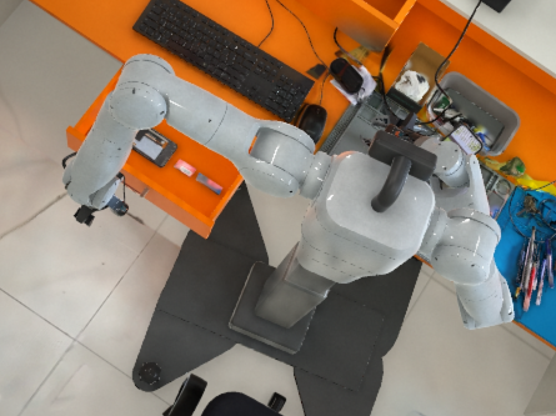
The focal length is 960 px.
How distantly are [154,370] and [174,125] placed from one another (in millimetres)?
1169

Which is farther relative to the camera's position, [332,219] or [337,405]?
[337,405]

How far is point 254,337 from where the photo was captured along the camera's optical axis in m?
2.853

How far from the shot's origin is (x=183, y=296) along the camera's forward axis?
2.863 m

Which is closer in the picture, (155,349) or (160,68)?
(160,68)

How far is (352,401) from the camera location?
2869mm

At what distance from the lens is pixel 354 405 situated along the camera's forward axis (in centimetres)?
286.6

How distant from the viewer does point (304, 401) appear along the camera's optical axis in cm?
284.4

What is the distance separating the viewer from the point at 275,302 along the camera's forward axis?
256.2 centimetres

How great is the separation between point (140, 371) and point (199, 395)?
564 mm

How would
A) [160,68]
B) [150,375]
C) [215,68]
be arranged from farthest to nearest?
[150,375] → [215,68] → [160,68]

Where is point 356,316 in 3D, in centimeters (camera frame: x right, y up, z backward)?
(24.2, -33.5, -293.8)

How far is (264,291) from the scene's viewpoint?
107.25 inches

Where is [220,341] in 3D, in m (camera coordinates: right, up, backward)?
(-0.171, -0.399, -2.850)

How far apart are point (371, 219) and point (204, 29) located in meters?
0.815

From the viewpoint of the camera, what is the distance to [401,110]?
2.378m

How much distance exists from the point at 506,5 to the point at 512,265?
0.625 metres
